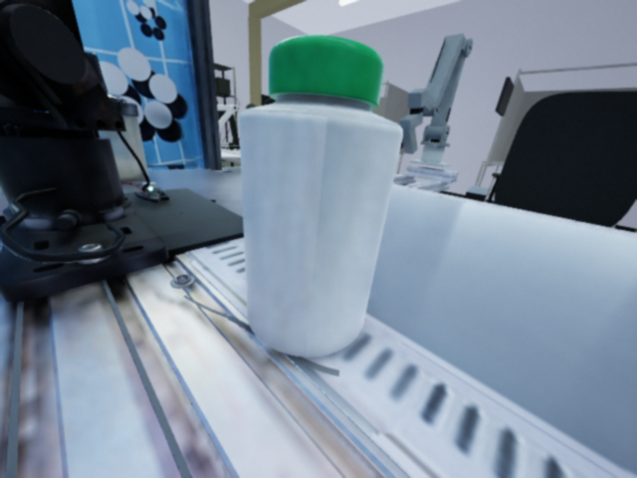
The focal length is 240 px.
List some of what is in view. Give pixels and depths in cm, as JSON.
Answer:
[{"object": "bottle", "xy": [336, 152], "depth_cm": 6.5}]

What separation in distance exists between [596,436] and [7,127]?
0.316 meters

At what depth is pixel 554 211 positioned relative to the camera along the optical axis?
3.507ft

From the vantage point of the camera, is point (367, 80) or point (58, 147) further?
point (58, 147)

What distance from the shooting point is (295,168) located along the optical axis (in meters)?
0.067

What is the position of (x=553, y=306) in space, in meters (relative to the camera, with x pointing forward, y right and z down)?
(0.147, 0.147, 0.042)

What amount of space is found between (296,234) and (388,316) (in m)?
0.079

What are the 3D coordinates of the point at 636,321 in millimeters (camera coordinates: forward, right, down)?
(140, 190, 49)

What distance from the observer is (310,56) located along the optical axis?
6.5cm

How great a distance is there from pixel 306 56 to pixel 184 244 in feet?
0.495

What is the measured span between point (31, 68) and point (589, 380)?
0.295 meters

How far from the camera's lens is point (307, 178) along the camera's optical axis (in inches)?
2.67

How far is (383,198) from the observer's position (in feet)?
0.266

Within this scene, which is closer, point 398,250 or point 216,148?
point 398,250

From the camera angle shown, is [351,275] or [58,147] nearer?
[351,275]

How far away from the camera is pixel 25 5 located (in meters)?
0.111

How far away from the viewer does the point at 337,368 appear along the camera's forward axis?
0.094 metres

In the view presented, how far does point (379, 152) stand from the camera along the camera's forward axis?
0.070 metres
